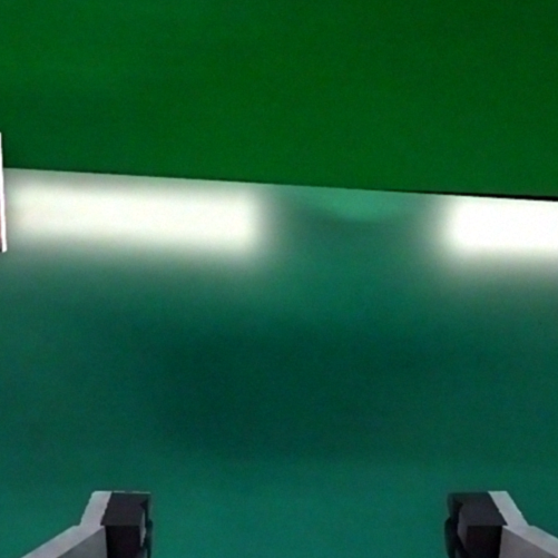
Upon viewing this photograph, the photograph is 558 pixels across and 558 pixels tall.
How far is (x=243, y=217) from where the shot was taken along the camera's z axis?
9.02 inches

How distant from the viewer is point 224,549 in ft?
0.842

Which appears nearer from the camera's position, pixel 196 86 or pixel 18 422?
pixel 196 86

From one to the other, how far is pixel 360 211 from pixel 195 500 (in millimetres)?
121

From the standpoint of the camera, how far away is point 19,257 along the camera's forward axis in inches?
9.25

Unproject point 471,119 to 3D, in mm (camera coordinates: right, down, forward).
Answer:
(61, -51, 224)

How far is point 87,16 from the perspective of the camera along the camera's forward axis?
0.725ft

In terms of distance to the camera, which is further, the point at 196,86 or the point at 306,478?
the point at 306,478

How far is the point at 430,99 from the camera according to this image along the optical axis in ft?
0.730

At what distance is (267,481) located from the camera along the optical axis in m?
0.250

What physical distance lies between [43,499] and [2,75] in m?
0.152

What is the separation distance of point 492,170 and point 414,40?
0.159ft

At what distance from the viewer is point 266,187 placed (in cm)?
22.7

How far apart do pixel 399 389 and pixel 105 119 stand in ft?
0.441

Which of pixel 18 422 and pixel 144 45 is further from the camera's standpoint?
pixel 18 422

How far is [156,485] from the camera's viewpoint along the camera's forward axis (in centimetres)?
25.2

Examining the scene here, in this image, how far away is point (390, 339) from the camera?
0.775 ft

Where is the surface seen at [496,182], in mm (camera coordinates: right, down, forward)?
(70, -31, 228)

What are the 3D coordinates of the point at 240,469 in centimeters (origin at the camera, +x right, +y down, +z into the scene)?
(-1.4, 6.9, 24.9)

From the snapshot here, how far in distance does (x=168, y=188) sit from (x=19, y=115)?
0.056m
